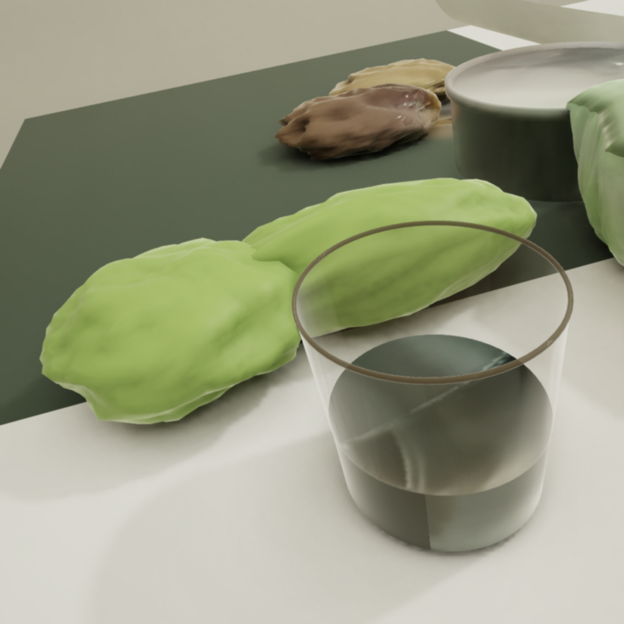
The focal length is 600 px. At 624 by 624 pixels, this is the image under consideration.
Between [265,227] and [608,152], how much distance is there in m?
0.165

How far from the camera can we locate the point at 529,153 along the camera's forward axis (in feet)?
1.238

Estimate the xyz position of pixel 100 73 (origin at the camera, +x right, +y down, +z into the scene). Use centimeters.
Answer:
(-29.0, -32.7, 82.2)

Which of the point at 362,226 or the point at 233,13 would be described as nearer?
the point at 362,226

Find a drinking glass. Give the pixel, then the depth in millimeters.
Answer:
(463, 476), 176 millimeters

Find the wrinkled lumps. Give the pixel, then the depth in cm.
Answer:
[377,119], 48.9 cm

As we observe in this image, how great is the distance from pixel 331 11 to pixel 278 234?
0.752 metres

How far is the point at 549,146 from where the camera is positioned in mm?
369

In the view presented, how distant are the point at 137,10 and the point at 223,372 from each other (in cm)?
73.3

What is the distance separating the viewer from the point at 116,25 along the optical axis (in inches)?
31.55

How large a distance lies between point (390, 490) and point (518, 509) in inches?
1.74

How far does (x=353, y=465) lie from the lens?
20.0cm

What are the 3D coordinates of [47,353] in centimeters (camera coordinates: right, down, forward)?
(-11.7, 1.8, 26.4)

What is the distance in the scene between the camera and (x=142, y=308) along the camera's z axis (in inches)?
9.64

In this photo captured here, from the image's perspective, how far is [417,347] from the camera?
0.241 meters

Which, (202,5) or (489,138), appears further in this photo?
(202,5)

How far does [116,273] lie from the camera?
27.3 cm

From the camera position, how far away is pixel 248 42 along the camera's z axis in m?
0.880

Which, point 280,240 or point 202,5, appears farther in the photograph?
point 202,5
